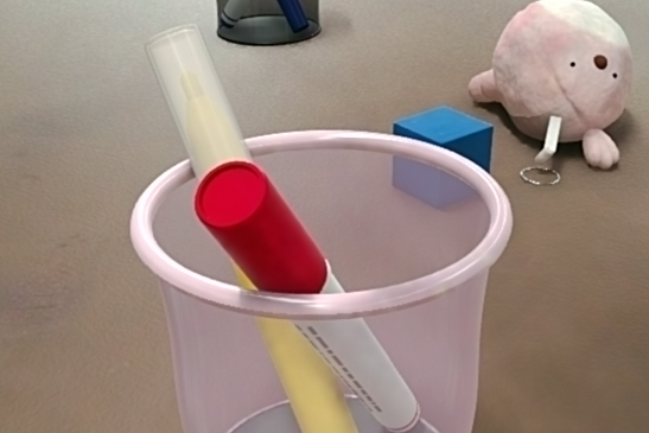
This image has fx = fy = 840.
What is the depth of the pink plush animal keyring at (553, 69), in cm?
47.0
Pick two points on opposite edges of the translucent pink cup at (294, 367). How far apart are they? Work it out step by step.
Real size ≈ 7.5 cm
Edges: (176, 396), (480, 323)
Size in pixels = √((480 − 176)² + (396 − 323)²) = 313 px
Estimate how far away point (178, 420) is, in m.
0.279
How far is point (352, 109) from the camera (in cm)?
51.8
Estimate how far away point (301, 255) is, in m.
0.160
